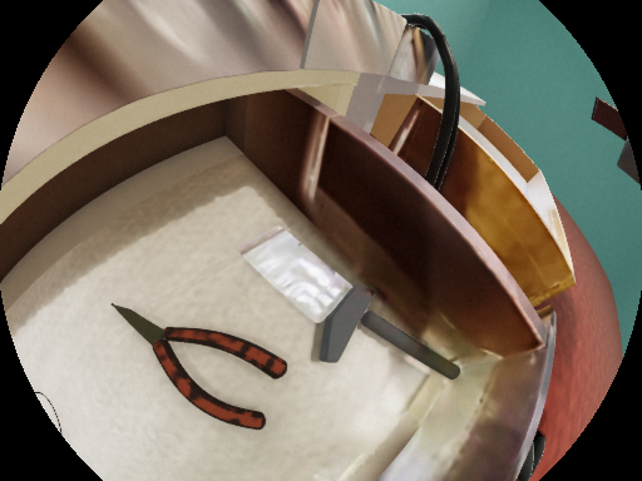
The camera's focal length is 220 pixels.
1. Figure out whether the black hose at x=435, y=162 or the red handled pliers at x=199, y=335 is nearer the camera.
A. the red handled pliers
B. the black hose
A. the red handled pliers
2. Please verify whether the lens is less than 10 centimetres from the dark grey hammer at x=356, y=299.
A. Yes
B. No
B. No
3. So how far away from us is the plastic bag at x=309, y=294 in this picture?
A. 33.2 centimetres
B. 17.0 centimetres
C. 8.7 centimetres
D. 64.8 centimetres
B. 17.0 centimetres
